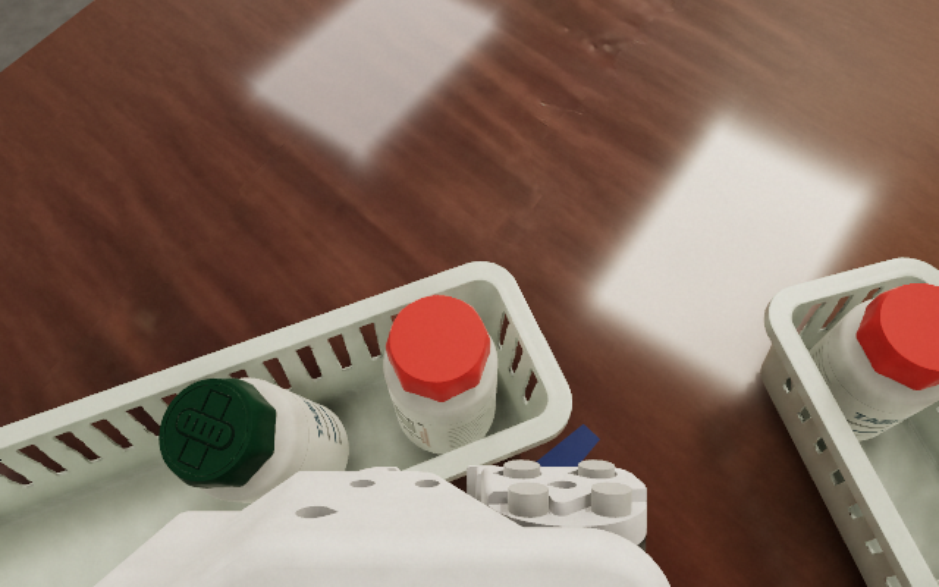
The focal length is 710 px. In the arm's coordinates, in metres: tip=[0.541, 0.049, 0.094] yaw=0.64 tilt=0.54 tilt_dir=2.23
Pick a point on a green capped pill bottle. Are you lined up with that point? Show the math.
Green capped pill bottle: at (275, 432)
Spot straight below the gripper: (472, 564)
Error right in the picture ~ -0.069 m
Error up in the picture ~ 0.034 m
Picture right, in the arm's axes = (cos(yaw), sin(yaw)) = (cos(0.64), sin(0.64)) = (0.802, 0.597)
Picture up, in the arm's axes = (-sin(yaw), cos(yaw)) = (-0.597, 0.802)
Move = error right * picture right + error up * picture up = -0.069 * (0.802, 0.597) + 0.034 * (-0.597, 0.802) = (-0.076, -0.014) m
New position = tip + move = (0.541, 0.049) + (-0.076, -0.014) = (0.465, 0.035) m
Length of the move = sqrt((-0.076)**2 + (-0.014)**2) = 0.077 m
Lined up (within 0.02 m)? 0.077 >= 0.02, so no
